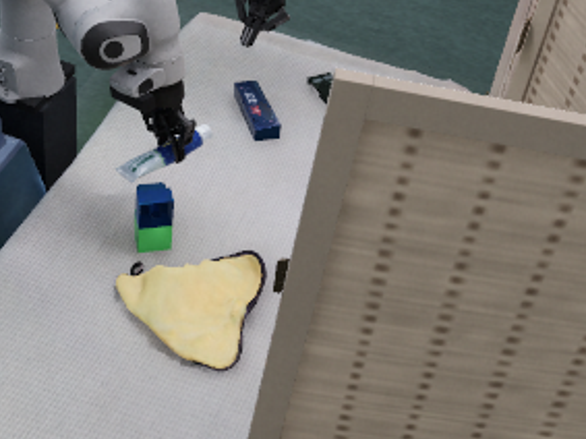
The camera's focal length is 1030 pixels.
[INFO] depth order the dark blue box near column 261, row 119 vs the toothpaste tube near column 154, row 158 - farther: The dark blue box
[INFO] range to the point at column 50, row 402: 1.69 m
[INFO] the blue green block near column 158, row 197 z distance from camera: 1.86 m
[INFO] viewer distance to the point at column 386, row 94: 0.77 m
